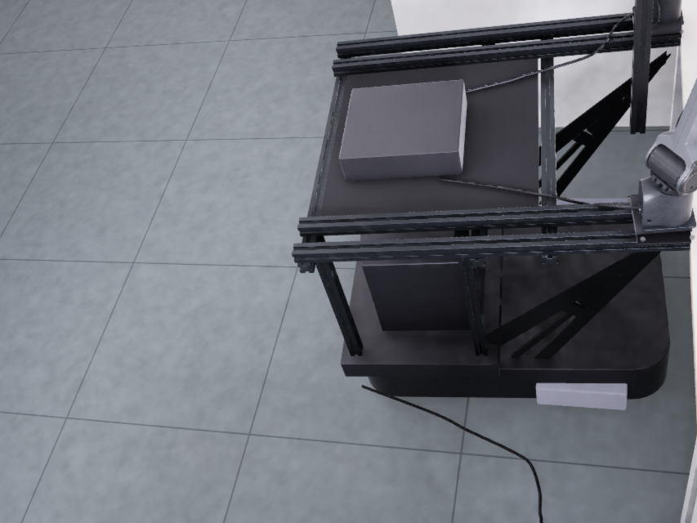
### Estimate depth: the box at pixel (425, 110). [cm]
193 cm.

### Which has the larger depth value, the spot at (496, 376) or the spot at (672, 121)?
The spot at (672, 121).

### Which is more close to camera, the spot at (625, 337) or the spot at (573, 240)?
The spot at (573, 240).

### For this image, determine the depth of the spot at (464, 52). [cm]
210 cm.

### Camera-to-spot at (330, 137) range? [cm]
206 cm.

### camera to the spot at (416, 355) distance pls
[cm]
221 cm.

